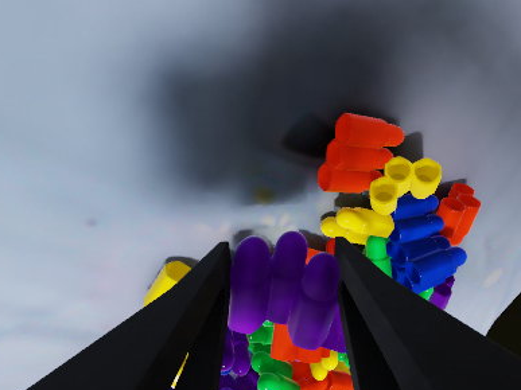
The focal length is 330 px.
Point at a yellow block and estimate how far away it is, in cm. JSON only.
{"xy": [353, 226], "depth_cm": 18.3}
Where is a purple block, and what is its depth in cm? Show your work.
Pixel: (263, 296)
Endpoints: (230, 272), (337, 299)
Apparent span = √((337 − 230)² + (299 − 272)²) = 110 px
True span ≈ 3.7 cm
Depth = focal length × true span ÷ apparent span = 330 × 3.7 ÷ 110 = 11.1 cm
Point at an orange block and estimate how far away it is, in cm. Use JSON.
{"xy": [459, 221], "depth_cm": 21.3}
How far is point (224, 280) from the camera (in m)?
0.101
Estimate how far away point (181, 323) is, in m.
0.064
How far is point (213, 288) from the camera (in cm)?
8.8
